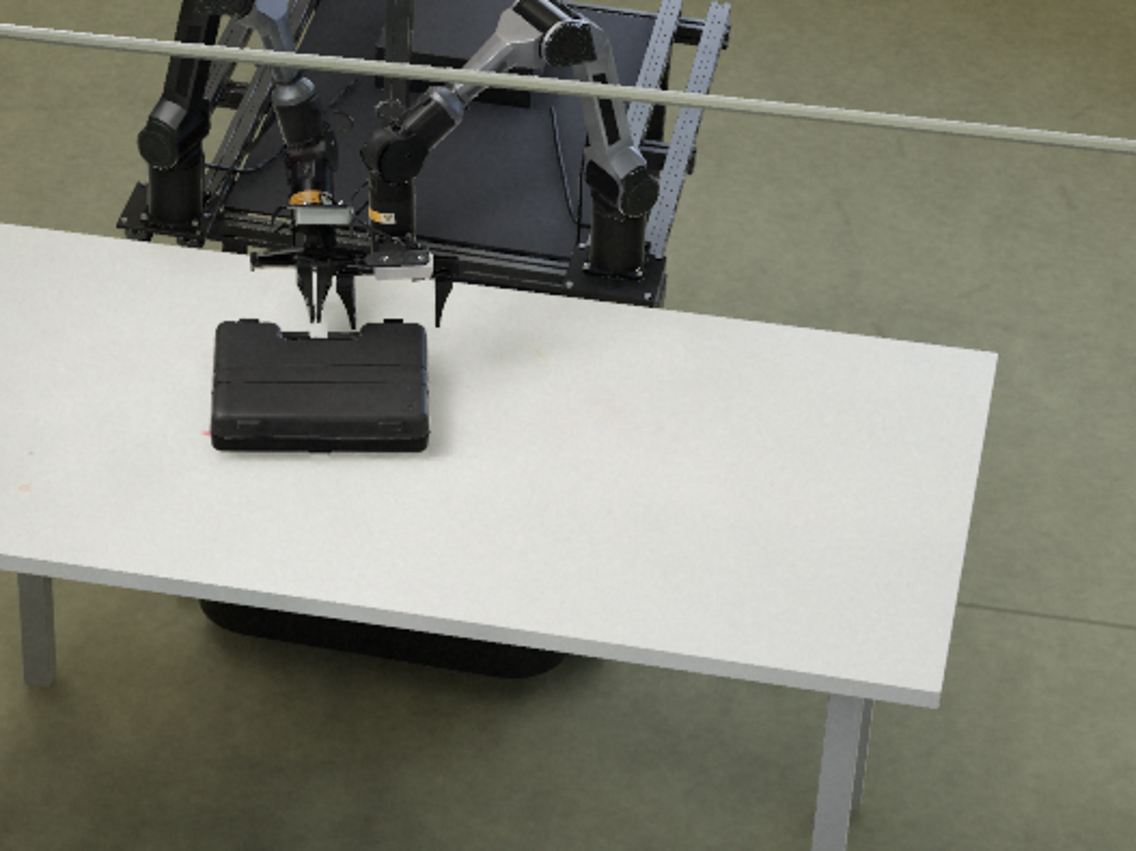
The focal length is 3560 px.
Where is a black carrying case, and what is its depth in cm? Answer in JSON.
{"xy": [337, 375], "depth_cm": 443.8}
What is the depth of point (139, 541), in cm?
426.3
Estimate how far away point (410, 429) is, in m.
4.378
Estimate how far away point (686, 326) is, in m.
4.633
